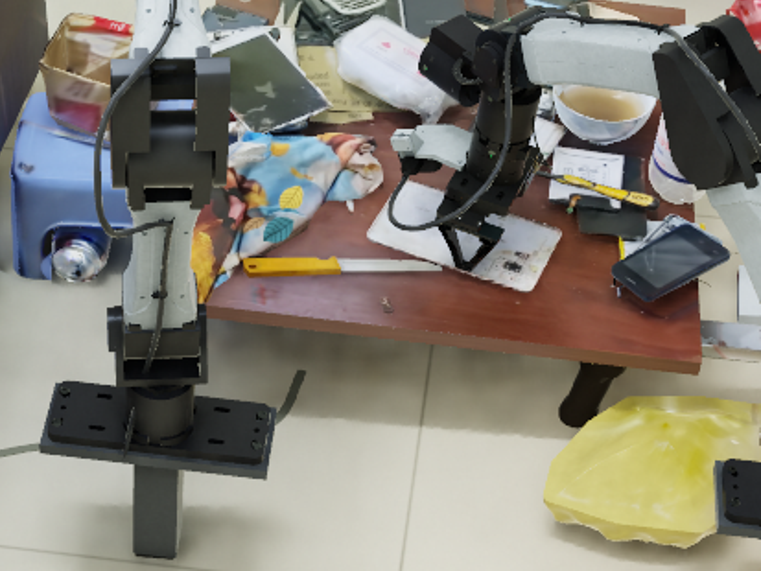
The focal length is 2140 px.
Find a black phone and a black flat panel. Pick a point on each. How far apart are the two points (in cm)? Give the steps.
Black phone: pixel (647, 275), depth ≈ 213.3 cm
Black flat panel: pixel (636, 227), depth ≈ 221.1 cm
Gap across the image ≈ 5.0 cm
Depth gap = 221.1 − 213.3 = 7.8 cm
Total distance = √(gap across the image² + depth gap²) = √(5.0² + 7.8²) = 9.3 cm
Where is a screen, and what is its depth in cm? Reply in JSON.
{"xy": [282, 87], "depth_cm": 231.6}
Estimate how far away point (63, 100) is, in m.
2.283
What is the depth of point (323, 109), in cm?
228.4
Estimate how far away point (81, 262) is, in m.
2.337
